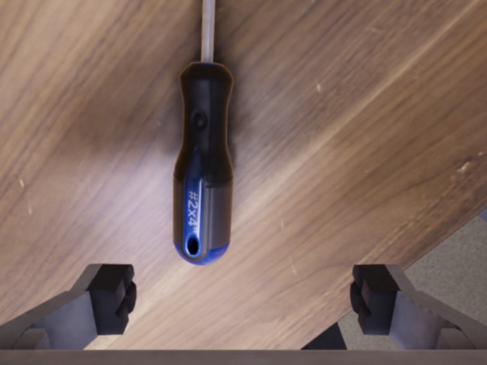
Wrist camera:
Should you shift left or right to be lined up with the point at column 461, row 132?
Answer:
right
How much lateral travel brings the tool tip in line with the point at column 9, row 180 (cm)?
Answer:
14.3 cm left
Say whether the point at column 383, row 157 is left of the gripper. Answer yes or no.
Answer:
no
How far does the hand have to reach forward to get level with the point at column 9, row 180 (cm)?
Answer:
9.3 cm
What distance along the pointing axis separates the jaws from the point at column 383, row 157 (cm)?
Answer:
9.7 cm
